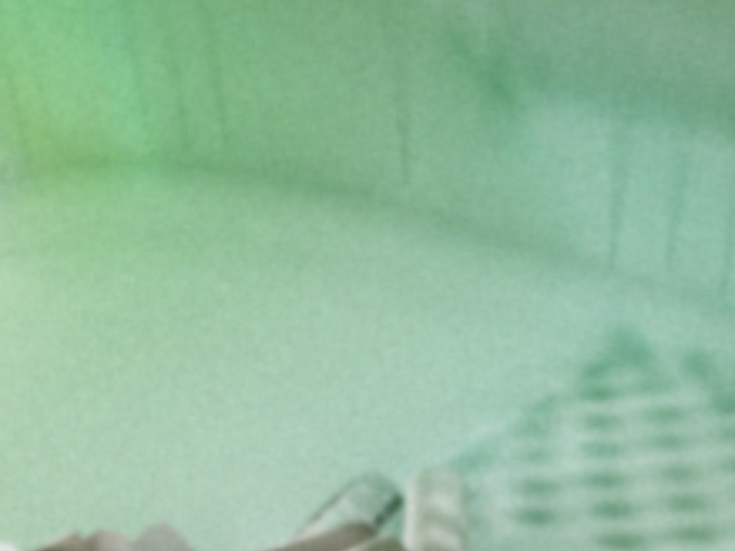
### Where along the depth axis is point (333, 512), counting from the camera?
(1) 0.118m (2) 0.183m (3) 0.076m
(2) 0.183m

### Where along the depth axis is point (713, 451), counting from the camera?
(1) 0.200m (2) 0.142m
(1) 0.200m

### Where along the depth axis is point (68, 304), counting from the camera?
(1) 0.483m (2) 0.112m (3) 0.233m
(3) 0.233m

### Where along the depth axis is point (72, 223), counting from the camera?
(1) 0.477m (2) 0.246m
(2) 0.246m

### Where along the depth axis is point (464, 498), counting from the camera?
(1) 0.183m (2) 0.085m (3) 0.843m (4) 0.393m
(1) 0.183m

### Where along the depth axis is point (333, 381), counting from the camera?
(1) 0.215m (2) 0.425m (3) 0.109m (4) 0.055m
(1) 0.215m

